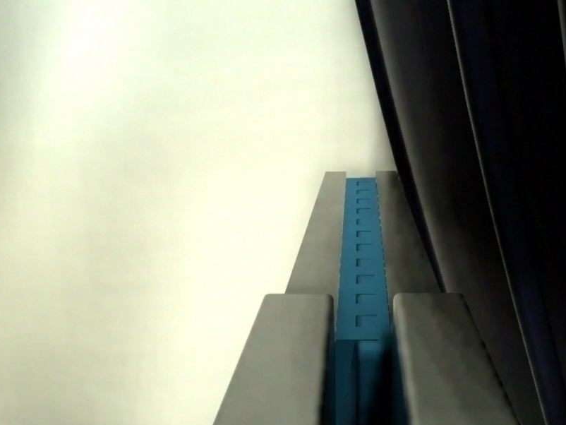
Where's the spot at pixel <133, 75> relative to the claw, left or right? Use a full sentence.
Answer: Horizontally, the spot at pixel <133, 75> is offset from the gripper to the left.
Does reaching the spot at pixel <176, 32> mean moving the hand left or right? Use a full sentence.
Answer: The lateral correction needed for the spot at pixel <176, 32> is to the left.
Is the spot at pixel <214, 341> less than 1 inch from where the fingers end? True or false?
Answer: false
what depth is the spot at pixel <176, 32> at
Use inches. No need to be exact. Use a full sentence.
Answer: Looking through the camera, the spot at pixel <176, 32> is about 4 inches away.
